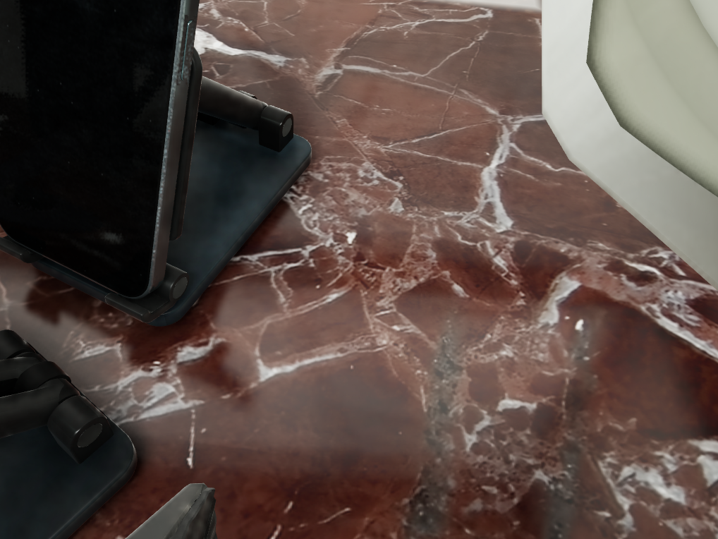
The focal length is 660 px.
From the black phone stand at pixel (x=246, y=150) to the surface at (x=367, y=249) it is 0.074 metres.
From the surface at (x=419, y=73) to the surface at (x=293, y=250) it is 0.148 metres.
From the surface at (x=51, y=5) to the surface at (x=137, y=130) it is 0.044 metres.
